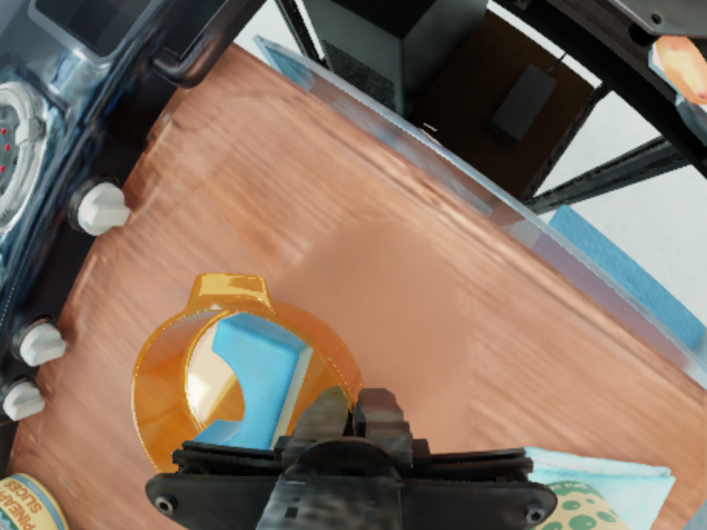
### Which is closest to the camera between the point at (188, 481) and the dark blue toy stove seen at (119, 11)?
point at (188, 481)

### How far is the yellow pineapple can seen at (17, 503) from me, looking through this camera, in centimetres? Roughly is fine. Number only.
20

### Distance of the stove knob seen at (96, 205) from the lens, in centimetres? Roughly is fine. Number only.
19

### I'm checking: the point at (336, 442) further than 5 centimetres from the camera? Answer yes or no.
yes

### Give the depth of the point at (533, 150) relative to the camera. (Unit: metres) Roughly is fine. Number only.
0.68

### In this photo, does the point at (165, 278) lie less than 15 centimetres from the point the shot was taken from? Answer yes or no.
no

